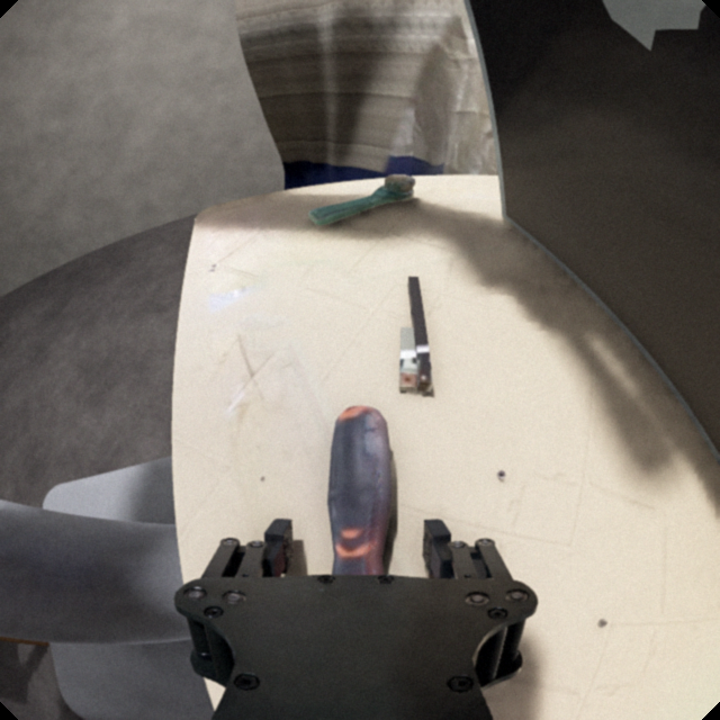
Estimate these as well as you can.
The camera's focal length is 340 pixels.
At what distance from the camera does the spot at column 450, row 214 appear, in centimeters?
approximately 35.0 cm

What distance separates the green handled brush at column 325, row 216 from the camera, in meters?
approximately 0.315 m

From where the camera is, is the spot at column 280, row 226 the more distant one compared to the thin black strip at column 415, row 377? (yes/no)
yes

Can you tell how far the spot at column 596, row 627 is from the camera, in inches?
approximately 4.0 in

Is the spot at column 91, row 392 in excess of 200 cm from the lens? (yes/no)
no

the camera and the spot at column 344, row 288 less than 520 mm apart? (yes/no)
yes

